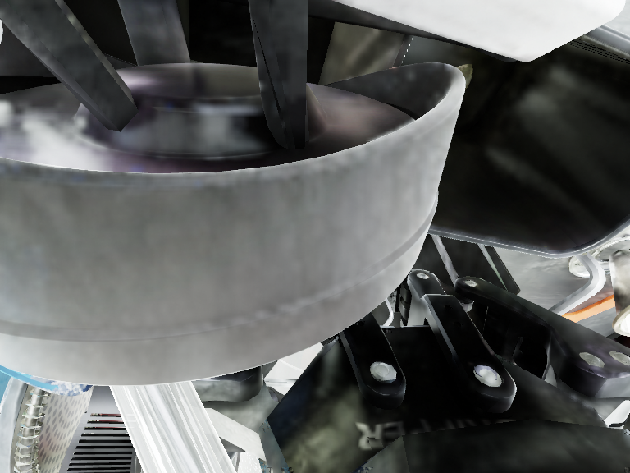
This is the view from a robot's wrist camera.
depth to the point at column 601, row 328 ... 0.51 m
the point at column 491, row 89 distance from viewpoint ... 0.16 m
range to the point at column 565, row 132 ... 0.12 m
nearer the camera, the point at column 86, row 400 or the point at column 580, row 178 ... the point at column 580, row 178
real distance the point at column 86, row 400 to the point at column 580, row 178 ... 0.25 m
